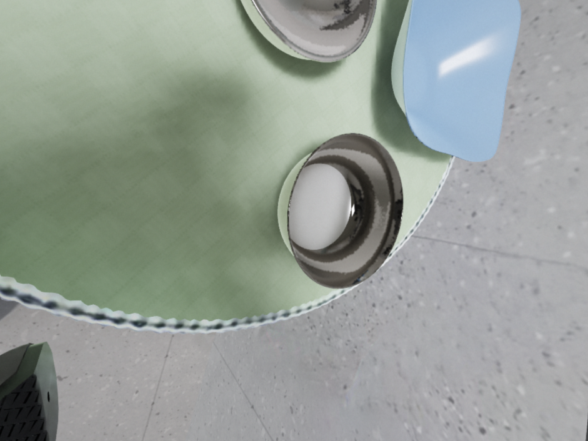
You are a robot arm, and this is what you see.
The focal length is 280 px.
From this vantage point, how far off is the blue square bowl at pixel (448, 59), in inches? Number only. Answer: 13
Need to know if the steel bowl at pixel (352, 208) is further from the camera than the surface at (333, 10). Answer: yes
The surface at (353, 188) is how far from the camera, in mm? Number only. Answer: 288
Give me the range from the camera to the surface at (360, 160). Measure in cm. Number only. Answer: 26
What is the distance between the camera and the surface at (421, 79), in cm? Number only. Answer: 33
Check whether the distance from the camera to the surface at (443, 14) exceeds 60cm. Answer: no
